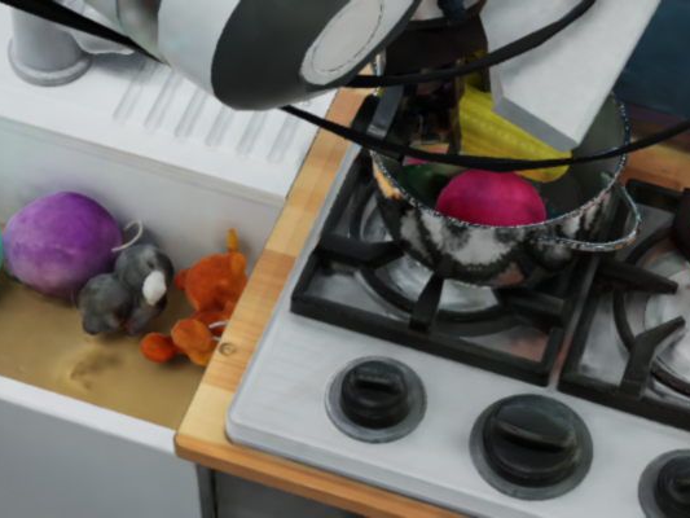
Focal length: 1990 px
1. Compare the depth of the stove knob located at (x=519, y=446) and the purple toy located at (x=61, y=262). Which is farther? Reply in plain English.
I'd go with the purple toy.
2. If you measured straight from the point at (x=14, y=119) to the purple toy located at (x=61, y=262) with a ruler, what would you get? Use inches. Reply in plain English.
roughly 3.3 inches
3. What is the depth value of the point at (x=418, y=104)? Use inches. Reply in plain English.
Depth: 37.1 inches.
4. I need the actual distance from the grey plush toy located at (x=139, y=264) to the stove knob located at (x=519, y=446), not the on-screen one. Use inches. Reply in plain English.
~10.8 inches
